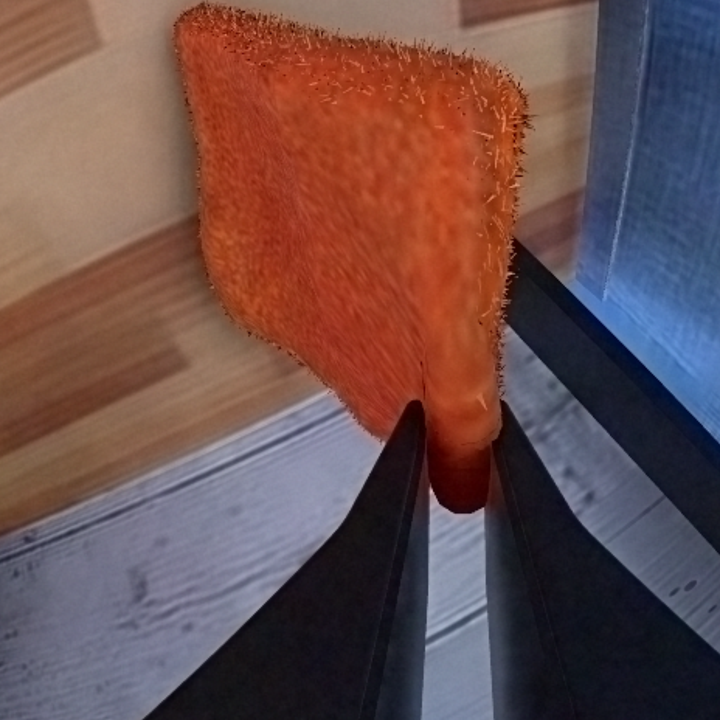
Between the point at (373,390) and the folded orange towel near (337,227), the lens is nearest to the folded orange towel near (337,227).
The folded orange towel near (337,227) lies at a distance from the point at (373,390) of about 3.8 cm.
Seen from the camera, the point at (261,73) lies at a depth of 7.5 cm.
The point at (315,62) is at a depth of 6.6 cm.
Of the point at (213,69) and the point at (247,263), the lower depth value goes to the point at (213,69).
Of the point at (396,342) and the point at (655,717), nearest the camera position is the point at (655,717).
